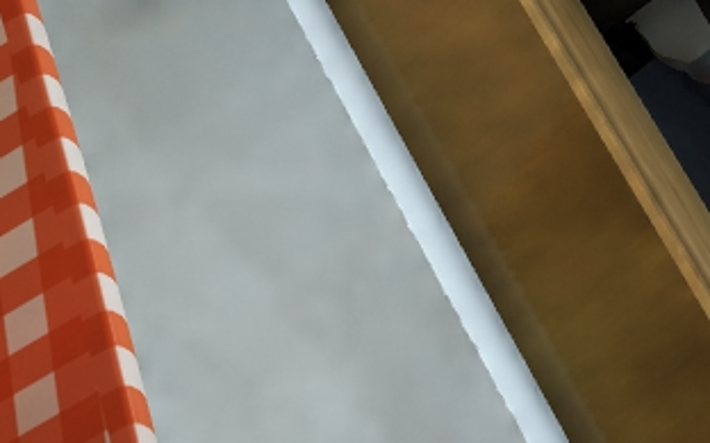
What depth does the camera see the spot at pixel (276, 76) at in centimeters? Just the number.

38.5

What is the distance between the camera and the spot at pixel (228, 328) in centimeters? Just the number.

38.4

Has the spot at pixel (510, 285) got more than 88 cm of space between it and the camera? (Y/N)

N.

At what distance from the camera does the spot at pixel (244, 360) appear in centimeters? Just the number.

38.2

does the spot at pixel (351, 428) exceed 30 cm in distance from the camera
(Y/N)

Y.

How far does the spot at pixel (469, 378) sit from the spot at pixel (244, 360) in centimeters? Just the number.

4.0

